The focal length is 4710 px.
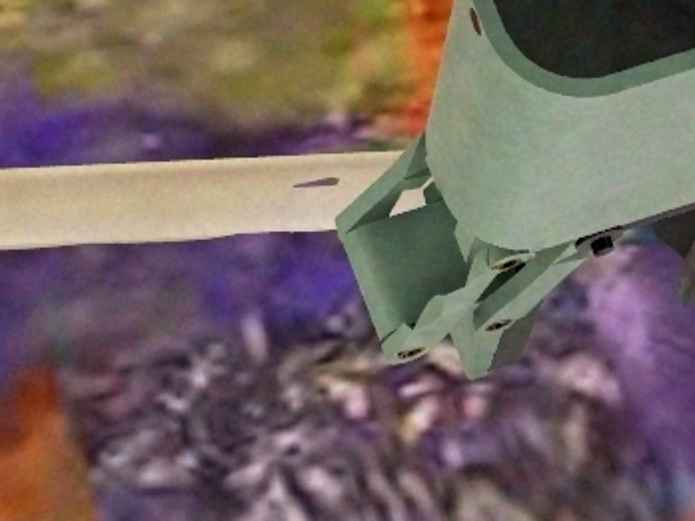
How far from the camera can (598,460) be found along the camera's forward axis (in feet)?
3.507

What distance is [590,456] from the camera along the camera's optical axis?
1.069 meters

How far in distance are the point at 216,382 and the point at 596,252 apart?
0.517 ft

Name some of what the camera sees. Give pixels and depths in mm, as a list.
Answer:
- light wooden ruler [8, 210]: 1105 mm

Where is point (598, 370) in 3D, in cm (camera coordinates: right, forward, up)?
(5.7, 107.6, -2.5)

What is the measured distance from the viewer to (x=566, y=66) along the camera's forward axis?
2.779 feet

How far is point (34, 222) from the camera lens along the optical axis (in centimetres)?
110.3

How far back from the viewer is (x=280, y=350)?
42.73 inches

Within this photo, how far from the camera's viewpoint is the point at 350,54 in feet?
3.691

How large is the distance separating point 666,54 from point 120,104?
11.51 inches

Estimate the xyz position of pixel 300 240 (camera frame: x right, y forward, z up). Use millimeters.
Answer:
(-11, 1099, 5)

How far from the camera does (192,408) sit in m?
1.077

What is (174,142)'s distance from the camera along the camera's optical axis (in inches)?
43.91
